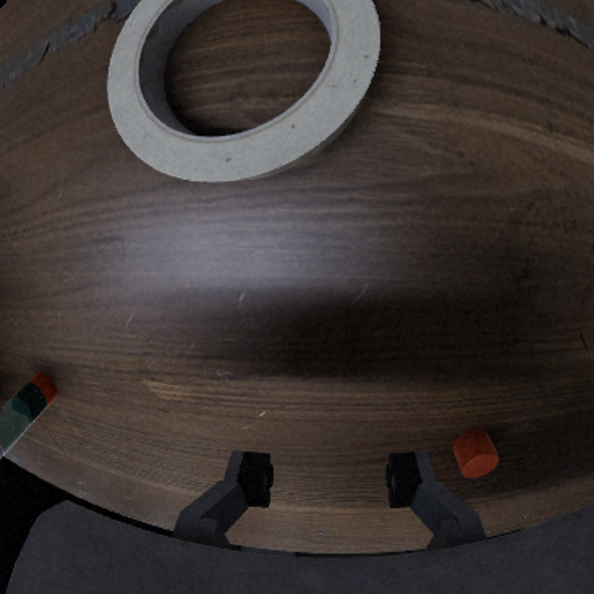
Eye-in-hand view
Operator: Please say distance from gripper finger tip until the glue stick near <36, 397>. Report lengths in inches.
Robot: 9.1
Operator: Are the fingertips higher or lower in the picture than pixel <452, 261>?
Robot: lower
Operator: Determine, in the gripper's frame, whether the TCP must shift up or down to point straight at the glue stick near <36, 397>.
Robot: down
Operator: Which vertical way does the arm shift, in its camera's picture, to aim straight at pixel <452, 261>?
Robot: up
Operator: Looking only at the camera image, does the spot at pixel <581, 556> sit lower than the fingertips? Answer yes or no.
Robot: yes
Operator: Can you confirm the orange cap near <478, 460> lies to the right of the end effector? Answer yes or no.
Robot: yes
